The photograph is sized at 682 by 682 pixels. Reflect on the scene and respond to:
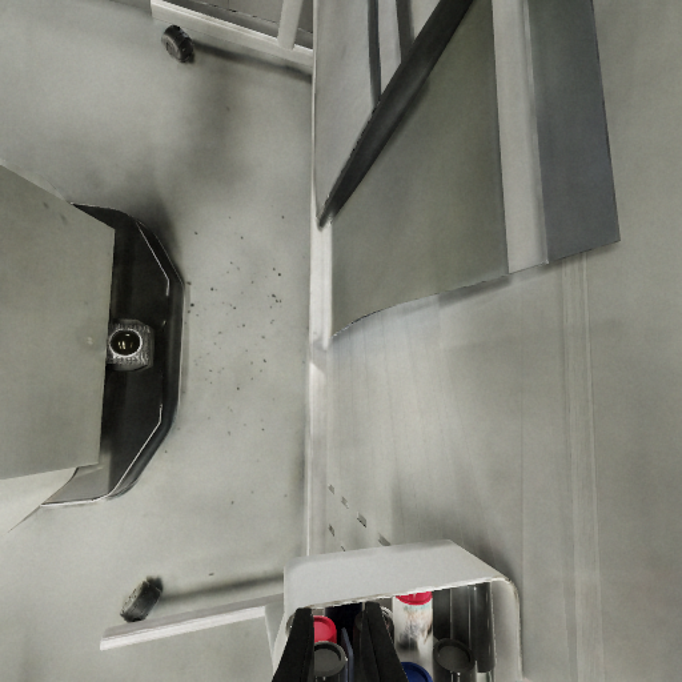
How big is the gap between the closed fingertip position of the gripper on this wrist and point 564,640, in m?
0.073

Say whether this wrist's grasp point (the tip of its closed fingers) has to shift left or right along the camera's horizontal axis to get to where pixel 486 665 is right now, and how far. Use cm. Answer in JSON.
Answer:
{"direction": "right", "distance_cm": 5.4}

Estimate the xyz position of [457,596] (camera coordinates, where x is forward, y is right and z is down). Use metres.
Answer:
(0.132, 0.045, 0.098)

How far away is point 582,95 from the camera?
0.362 ft

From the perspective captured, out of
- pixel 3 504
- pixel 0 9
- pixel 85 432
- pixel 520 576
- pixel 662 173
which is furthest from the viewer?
pixel 0 9

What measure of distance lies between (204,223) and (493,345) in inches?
31.37

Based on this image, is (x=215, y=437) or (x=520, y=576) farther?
(x=215, y=437)

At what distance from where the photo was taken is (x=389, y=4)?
0.717ft

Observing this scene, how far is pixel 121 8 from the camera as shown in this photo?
0.794 m

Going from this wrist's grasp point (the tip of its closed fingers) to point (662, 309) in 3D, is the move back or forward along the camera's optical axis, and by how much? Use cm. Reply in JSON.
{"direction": "back", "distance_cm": 1.8}

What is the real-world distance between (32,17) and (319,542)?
3.804 ft

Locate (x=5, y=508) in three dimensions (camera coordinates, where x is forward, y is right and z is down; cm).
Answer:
(54.4, -52.8, 26.3)

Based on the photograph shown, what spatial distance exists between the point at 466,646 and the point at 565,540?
5.6cm

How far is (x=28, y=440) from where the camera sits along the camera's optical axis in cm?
40.1

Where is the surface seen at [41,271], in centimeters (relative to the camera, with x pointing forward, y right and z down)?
(42.1, -36.4, -8.5)

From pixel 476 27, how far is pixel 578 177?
0.103 metres

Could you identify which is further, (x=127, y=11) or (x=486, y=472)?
(x=127, y=11)

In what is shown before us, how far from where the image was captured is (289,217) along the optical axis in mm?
859

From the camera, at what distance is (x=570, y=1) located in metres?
0.116

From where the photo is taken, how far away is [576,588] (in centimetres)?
10.8

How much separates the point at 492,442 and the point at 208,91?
102.0cm

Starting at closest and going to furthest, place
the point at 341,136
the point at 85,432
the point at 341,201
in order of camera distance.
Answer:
the point at 341,136 < the point at 341,201 < the point at 85,432

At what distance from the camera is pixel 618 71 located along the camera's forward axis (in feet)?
0.333

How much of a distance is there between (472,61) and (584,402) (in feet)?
0.515

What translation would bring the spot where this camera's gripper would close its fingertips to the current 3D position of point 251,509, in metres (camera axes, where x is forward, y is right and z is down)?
(0.640, -0.194, 0.276)

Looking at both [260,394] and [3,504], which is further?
[260,394]

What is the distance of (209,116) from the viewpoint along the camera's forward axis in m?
0.827
